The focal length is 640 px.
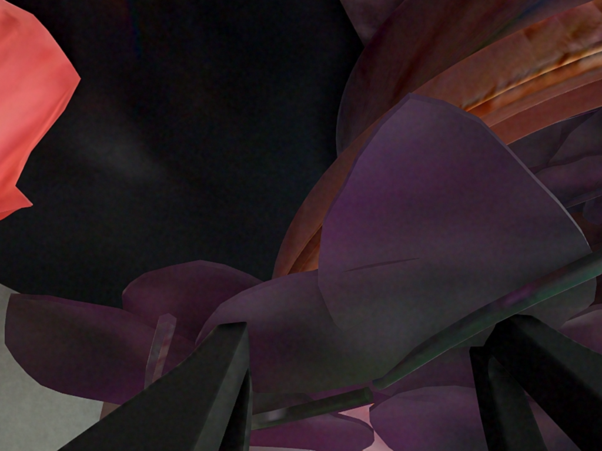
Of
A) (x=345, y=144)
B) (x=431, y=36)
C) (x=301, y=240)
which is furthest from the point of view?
(x=345, y=144)

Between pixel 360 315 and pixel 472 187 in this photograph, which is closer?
pixel 472 187

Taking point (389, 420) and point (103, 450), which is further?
point (389, 420)

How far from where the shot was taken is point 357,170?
0.276 feet

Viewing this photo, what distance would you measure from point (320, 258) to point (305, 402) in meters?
0.061

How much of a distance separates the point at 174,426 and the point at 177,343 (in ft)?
0.178

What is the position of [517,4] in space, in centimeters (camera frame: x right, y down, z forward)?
(7.3, -7.5, 21.7)

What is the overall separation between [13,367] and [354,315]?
532 mm

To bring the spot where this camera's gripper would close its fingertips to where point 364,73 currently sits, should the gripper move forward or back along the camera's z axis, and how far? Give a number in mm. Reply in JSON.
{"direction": "forward", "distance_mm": 142}

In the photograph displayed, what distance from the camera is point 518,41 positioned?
157mm

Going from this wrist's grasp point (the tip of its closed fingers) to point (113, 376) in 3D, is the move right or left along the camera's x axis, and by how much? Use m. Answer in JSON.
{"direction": "left", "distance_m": 0.057}

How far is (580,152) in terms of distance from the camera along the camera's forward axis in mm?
303

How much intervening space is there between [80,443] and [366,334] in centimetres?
5.8

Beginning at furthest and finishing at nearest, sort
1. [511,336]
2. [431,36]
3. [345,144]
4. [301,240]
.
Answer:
[345,144] → [431,36] → [301,240] → [511,336]

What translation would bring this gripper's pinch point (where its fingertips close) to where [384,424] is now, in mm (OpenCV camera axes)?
(8, 30, 23)

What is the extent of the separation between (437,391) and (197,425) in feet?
0.262

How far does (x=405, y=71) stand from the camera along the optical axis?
0.240 m

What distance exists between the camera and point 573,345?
0.100 metres

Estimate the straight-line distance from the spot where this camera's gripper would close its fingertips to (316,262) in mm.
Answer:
53

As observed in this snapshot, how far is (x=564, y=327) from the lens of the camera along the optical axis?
0.128 m

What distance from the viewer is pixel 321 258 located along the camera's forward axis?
0.331 feet

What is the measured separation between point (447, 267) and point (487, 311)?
0.40 inches

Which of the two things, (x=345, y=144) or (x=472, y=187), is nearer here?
(x=472, y=187)

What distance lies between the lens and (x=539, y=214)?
8.8 centimetres

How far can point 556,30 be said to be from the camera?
6.02 inches

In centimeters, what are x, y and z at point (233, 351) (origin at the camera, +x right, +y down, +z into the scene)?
(-1.1, 2.1, 10.5)

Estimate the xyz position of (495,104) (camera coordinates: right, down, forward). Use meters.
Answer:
(0.045, -0.028, 0.149)
